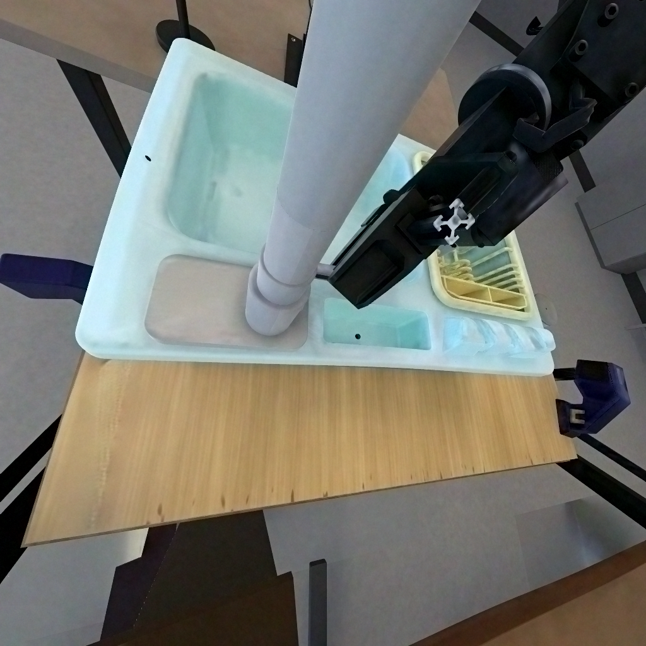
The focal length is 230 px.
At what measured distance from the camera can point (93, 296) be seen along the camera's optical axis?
0.382 feet

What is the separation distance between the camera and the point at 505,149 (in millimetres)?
96

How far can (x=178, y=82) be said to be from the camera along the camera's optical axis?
0.17 meters

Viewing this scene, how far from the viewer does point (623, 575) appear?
19.1 centimetres

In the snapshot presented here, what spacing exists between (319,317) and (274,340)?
0.04 metres

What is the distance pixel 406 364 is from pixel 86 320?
19.4 cm

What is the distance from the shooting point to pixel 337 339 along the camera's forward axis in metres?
0.20

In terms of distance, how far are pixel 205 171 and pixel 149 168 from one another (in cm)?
7.8

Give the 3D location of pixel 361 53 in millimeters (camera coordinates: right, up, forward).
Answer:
(5, 32, 27)

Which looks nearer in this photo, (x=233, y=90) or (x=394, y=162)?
(x=233, y=90)

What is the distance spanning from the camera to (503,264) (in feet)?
0.88

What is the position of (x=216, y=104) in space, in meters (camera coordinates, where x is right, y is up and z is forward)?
(-0.097, 0.199, 0.206)

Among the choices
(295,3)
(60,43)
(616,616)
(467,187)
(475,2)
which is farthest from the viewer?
(295,3)

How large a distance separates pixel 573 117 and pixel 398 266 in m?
0.07

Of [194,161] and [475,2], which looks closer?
[475,2]

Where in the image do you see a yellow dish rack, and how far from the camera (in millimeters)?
(455,294), 203 millimeters

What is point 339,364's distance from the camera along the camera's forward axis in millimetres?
160

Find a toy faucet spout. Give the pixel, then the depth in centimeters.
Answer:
(365, 58), 2.7 centimeters

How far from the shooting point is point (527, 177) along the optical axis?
0.10 meters
